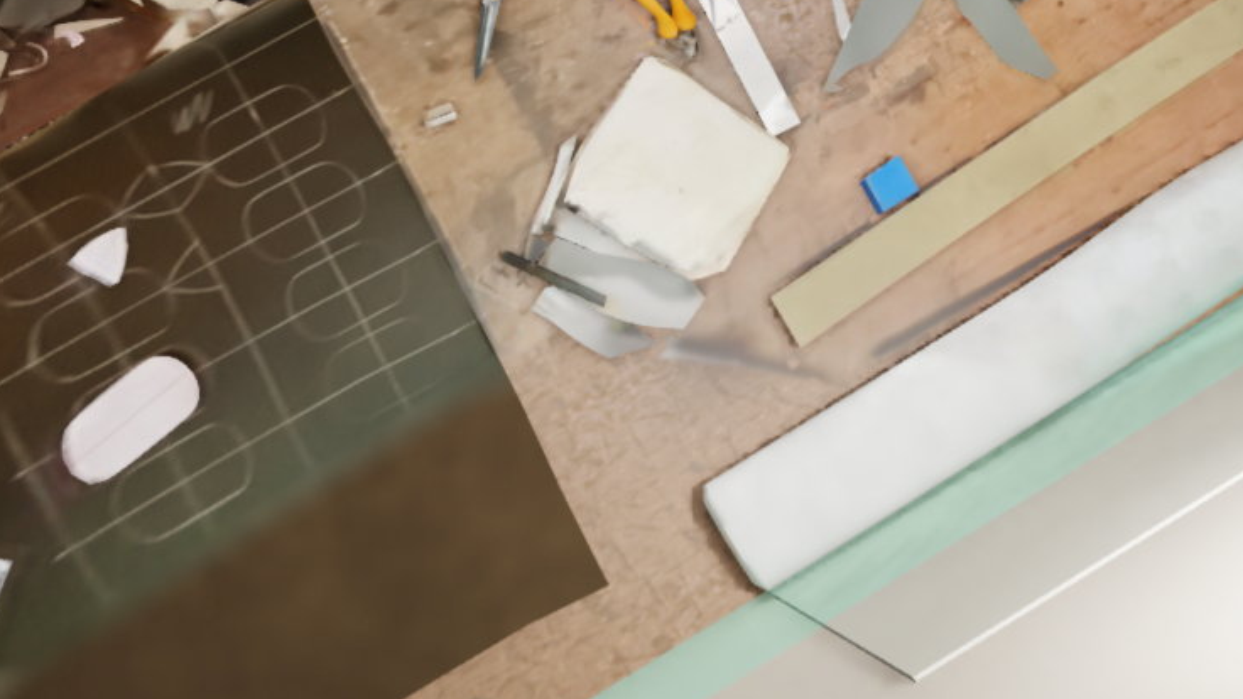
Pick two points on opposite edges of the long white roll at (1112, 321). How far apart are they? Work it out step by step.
Actual size ≈ 16.3 cm
Opposite edges: (1070, 255), (1136, 358)
Size in pixels = √((1136 - 1070)² + (358 - 255)²) = 122 px
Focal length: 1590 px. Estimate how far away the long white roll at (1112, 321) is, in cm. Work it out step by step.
Depth = focal length × actual size / size in pixels = 1590 × 16.3 / 122 = 212.4 cm
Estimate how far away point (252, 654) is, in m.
2.060
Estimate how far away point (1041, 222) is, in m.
2.169
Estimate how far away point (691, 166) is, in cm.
211.2
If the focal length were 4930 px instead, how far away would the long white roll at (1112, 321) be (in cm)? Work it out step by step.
Depth = focal length × actual size / size in pixels = 4930 × 16.3 / 122 = 658.7 cm
